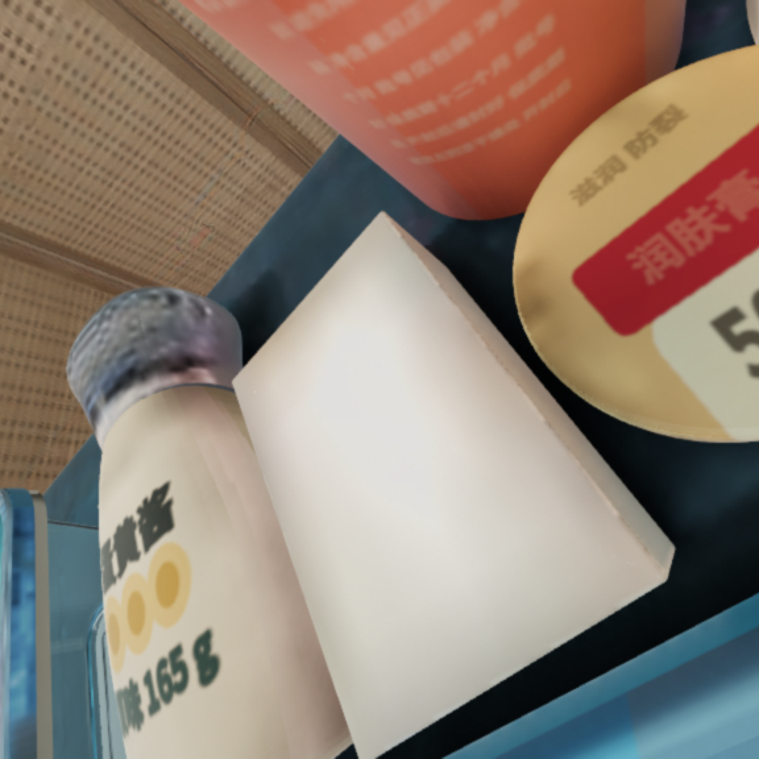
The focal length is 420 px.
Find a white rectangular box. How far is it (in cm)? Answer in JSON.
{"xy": [517, 510], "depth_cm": 6.9}
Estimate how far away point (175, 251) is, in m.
0.880
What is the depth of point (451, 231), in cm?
13.3
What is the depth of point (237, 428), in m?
0.122
